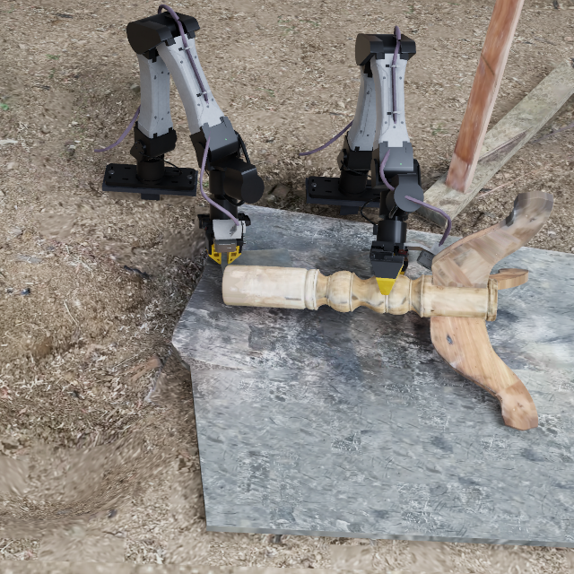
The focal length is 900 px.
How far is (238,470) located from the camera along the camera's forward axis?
1514 mm

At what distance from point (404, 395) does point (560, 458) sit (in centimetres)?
29.7

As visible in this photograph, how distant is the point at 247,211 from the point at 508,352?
644 millimetres

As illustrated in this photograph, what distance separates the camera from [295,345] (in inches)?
67.99

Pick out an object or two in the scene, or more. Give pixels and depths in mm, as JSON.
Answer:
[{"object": "reddish brown wooden post", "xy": [503, 27], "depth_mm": 1821}]

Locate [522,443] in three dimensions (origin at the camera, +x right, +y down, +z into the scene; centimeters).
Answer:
(42.1, 28.0, 161.0)

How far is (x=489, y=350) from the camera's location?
1652 millimetres

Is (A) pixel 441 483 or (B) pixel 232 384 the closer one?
(A) pixel 441 483

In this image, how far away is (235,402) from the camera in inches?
63.63

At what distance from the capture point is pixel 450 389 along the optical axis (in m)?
1.685

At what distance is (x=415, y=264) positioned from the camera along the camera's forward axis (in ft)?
6.320

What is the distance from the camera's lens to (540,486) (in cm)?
154.8

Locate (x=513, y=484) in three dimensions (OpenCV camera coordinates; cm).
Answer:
(38.8, 33.9, 154.5)

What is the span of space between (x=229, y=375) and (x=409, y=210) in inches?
17.61

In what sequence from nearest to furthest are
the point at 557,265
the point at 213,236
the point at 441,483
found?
the point at 441,483
the point at 213,236
the point at 557,265

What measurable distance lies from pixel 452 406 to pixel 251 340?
39.6cm

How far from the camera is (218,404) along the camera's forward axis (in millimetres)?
1608

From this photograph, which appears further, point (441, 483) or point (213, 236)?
point (213, 236)
